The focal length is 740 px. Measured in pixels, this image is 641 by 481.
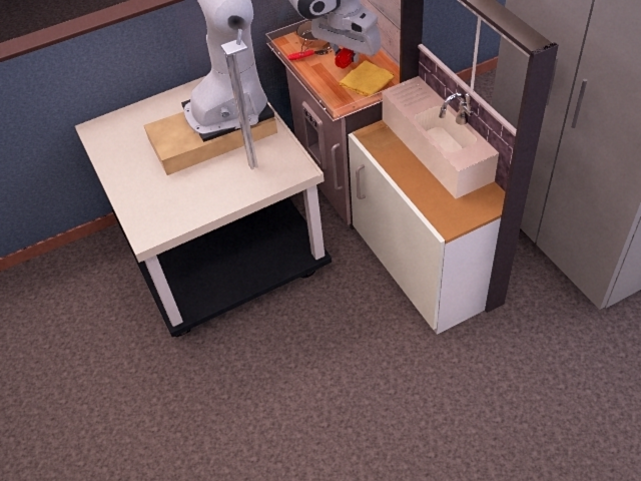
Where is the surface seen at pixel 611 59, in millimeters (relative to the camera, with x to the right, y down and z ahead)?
(632, -393, 1610)

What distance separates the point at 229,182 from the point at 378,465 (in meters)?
0.802

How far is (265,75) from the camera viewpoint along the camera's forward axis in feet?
7.651

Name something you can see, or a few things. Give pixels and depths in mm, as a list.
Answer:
- yellow towel (369,79): 2043 mm
- white cupboard (395,221): 1982 mm

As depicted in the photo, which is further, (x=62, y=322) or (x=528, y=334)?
(x=62, y=322)

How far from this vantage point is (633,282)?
2014mm

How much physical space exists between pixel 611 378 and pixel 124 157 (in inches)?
55.83

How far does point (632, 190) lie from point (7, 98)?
1.598 meters

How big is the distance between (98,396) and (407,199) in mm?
992

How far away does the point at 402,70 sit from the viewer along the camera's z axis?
1979 millimetres

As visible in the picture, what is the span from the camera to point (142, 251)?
1.771m

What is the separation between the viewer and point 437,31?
2.560m

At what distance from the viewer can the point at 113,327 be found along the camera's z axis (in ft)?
7.120

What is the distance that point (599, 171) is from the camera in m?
1.801

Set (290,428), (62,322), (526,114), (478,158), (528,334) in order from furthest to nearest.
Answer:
1. (62,322)
2. (528,334)
3. (290,428)
4. (478,158)
5. (526,114)

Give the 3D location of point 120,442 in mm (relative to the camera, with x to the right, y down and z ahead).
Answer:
(-521, 526, 1932)

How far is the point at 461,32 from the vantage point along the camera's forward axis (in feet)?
8.595

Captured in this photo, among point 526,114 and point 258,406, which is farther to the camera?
point 258,406
